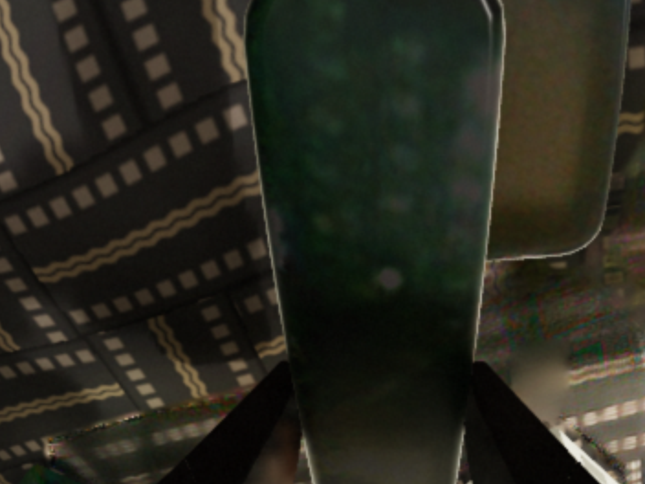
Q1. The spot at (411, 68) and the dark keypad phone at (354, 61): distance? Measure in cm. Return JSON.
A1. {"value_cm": 0.7}

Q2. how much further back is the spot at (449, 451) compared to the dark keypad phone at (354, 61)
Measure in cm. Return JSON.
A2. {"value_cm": 4.6}

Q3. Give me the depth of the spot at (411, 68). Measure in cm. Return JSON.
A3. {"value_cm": 6.8}

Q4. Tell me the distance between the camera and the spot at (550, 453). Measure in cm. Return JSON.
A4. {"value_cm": 7.9}

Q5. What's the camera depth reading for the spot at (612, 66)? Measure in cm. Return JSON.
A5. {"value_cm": 11.2}

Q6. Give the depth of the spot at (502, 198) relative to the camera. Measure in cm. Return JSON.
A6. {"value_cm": 13.5}

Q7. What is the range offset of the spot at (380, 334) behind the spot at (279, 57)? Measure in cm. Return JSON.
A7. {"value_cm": 2.6}

